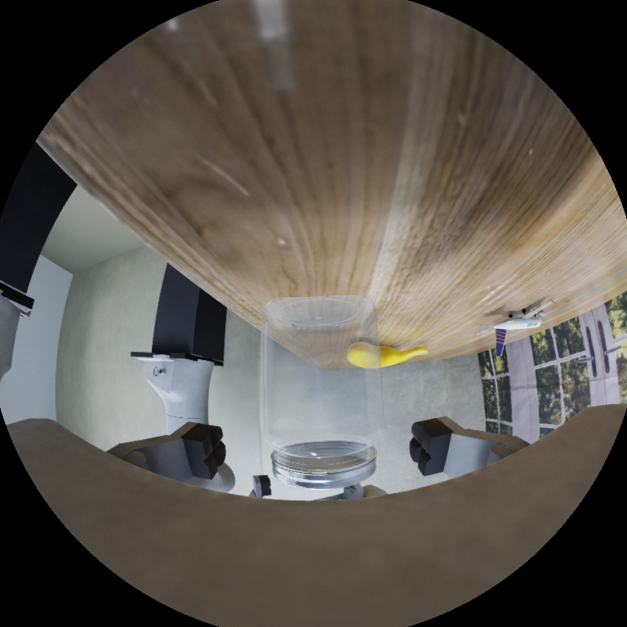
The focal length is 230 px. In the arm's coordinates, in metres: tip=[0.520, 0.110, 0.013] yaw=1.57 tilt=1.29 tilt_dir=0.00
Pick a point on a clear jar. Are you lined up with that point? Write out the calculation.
Clear jar: pixel (316, 334)
Spot straight below the gripper: (310, 256)
Offset right in the picture ≈ 0.001 m
Offset up in the picture ≈ -0.047 m
Picture right, in the arm's axes = (cos(yaw), sin(yaw)) = (cos(1.57), sin(1.57)) = (0.001, 1.000)
Picture up, in the arm's axes = (-sin(yaw), cos(yaw)) = (-1.000, 0.001)
Move = offset right × picture right + offset up × picture up = 0.001 × (0.001, 1.000) + (-0.047) × (-1.000, 0.001) = (0.047, 0.001) m
Goal = tip + move = (0.520, 0.110) + (0.047, 0.001) = (0.567, 0.111) m
Length of the move = √(0.047² + 0.001²) = 0.047 m
Lined up (within 0.02 m)? 0.047 ≥ 0.02, so no
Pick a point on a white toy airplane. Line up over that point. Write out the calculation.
White toy airplane: pixel (503, 326)
Spot straight below the gripper: (310, 256)
Offset right in the picture ≈ 0.218 m
Offset up in the picture ≈ -0.106 m
Picture right, in the arm's axes = (cos(yaw), sin(yaw)) = (cos(1.57), sin(1.57)) = (0.001, 1.000)
Picture up, in the arm's axes = (-sin(yaw), cos(yaw)) = (-1.000, 0.001)
Move = offset right × picture right + offset up × picture up = 0.218 × (0.001, 1.000) + (-0.106) × (-1.000, 0.001) = (0.106, 0.218) m
Goal = tip + move = (0.520, 0.110) + (0.106, 0.218) = (0.626, 0.328) m
Length of the move = √(0.106² + 0.218²) = 0.242 m
Lined up before the move (within 0.02 m)? 0.242 ≥ 0.02, so no
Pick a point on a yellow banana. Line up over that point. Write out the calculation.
Yellow banana: pixel (389, 353)
Spot straight below the gripper: (310, 256)
Offset right in the picture ≈ 0.120 m
Offset up in the picture ≈ -0.278 m
Picture right, in the arm's axes = (cos(yaw), sin(yaw)) = (cos(1.57), sin(1.57)) = (0.001, 1.000)
Picture up, in the arm's axes = (-sin(yaw), cos(yaw)) = (-1.000, 0.001)
Move = offset right × picture right + offset up × picture up = 0.120 × (0.001, 1.000) + (-0.278) × (-1.000, 0.001) = (0.278, 0.120) m
Goal = tip + move = (0.520, 0.110) + (0.278, 0.120) = (0.798, 0.230) m
Length of the move = √(0.278² + 0.120²) = 0.303 m
Lined up before the move (within 0.02 m)? 0.303 ≥ 0.02, so no
